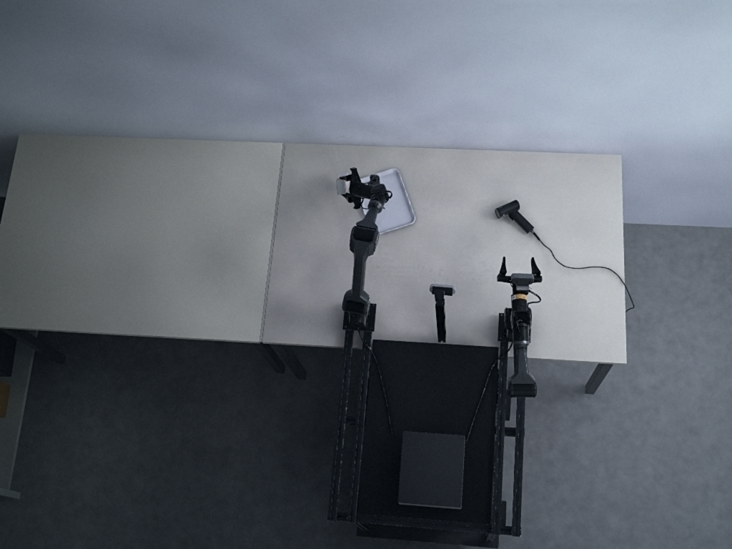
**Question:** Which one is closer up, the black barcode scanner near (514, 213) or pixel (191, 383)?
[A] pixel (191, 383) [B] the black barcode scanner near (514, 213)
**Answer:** [B] the black barcode scanner near (514, 213)

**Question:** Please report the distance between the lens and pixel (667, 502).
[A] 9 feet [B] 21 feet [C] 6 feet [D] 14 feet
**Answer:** [D] 14 feet

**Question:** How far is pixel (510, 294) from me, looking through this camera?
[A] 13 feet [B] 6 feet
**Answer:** [A] 13 feet

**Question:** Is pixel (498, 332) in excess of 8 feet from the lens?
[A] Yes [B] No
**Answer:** [A] Yes

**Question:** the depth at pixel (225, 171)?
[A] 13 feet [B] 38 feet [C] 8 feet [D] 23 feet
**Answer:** [A] 13 feet

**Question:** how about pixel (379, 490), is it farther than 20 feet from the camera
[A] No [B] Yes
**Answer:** [A] No

